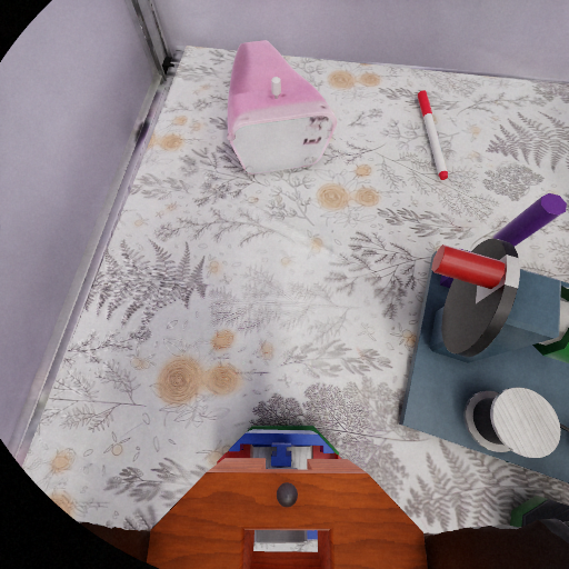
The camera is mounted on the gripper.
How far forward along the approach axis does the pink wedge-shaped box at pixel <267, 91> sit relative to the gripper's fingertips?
~0.27 m

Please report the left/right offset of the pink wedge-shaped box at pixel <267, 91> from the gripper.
0.02 m to the left

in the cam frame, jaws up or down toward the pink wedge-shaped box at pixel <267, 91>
up

